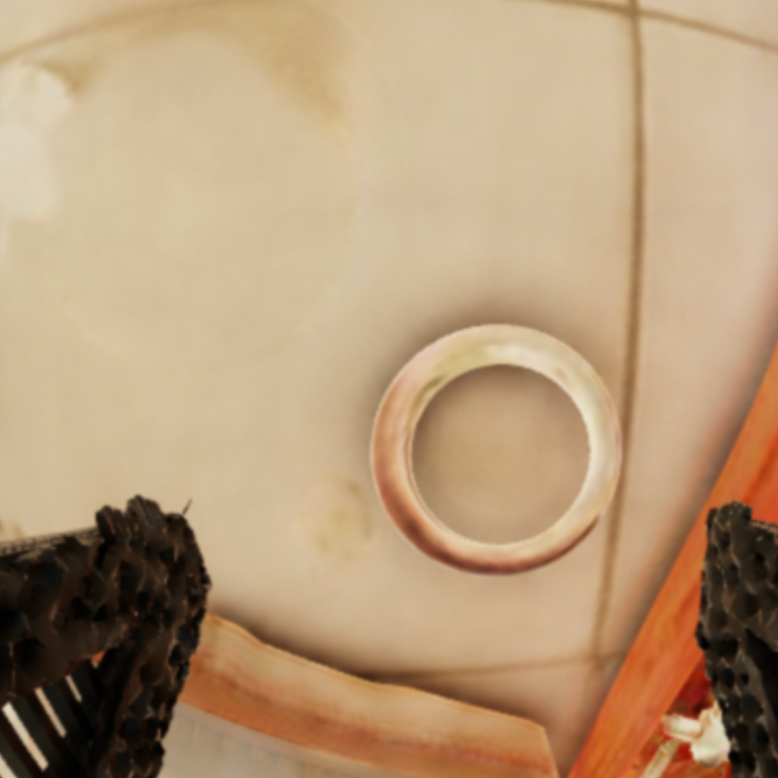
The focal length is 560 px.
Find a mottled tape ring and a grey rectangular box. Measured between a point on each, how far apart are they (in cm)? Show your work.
Mottled tape ring: pixel (417, 525), depth ~ 12.2 cm
Grey rectangular box: pixel (267, 766), depth ~ 14.4 cm
Difference in the image plane ~ 9.7 cm
Depth difference = 14.4 - 12.2 = 2.2 cm
Total distance = sqrt(difference in the image plane**2 + depth difference**2) = sqrt(9.7**2 + 2.2**2) = 9.9 cm
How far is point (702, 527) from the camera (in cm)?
15.7
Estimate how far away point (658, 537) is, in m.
0.17
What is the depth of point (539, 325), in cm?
14.0
